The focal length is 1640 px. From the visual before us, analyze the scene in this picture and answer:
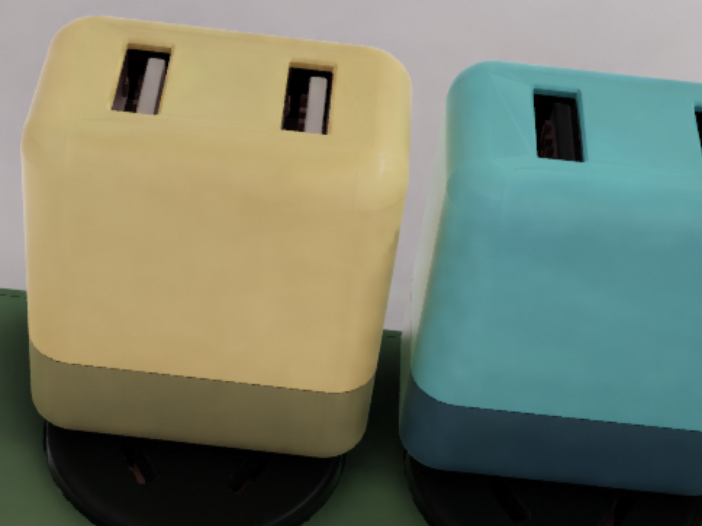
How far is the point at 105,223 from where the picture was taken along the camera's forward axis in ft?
0.57

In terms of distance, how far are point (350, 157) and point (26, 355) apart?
0.204 feet

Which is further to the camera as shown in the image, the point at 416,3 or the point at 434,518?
the point at 416,3

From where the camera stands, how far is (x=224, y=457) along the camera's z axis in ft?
0.65

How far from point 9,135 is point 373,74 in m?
0.13

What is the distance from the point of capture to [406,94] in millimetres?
182

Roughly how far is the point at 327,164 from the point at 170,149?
0.64 inches

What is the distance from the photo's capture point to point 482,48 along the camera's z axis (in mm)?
325

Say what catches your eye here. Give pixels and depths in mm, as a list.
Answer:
- yellow plug block [187, 207]: 171 mm
- blue plug block [630, 271]: 175 mm

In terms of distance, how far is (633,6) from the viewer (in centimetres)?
34.2

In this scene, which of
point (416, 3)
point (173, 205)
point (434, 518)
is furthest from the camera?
point (416, 3)

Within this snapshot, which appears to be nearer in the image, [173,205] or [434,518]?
[173,205]

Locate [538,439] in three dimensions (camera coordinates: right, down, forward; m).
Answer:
(0.022, 0.021, 0.193)

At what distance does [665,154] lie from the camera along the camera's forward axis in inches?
6.93

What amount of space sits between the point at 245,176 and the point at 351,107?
1.5 centimetres

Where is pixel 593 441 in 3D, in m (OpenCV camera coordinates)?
(0.028, 0.021, 0.193)

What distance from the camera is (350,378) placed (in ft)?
0.62

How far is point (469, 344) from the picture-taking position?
0.18 metres
